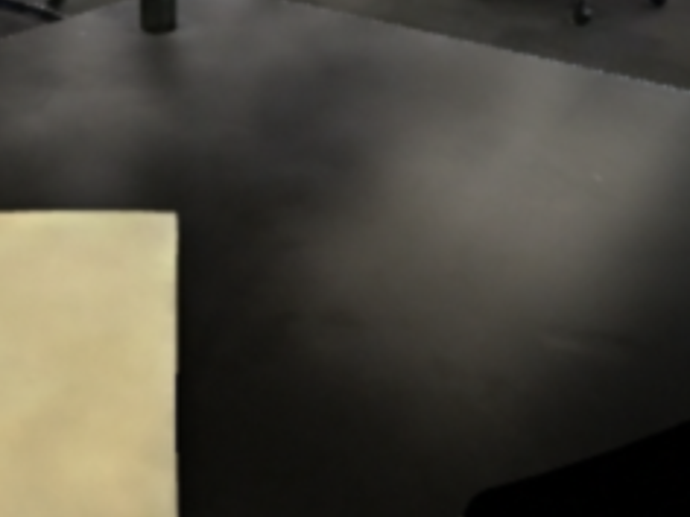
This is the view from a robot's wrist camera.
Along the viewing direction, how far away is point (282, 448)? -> 144 millimeters
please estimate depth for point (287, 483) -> 138 millimeters
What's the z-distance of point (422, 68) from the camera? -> 274 millimeters
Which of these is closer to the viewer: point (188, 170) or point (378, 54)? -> Point (188, 170)
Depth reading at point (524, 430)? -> 157 millimeters
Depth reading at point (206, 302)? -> 169 millimeters
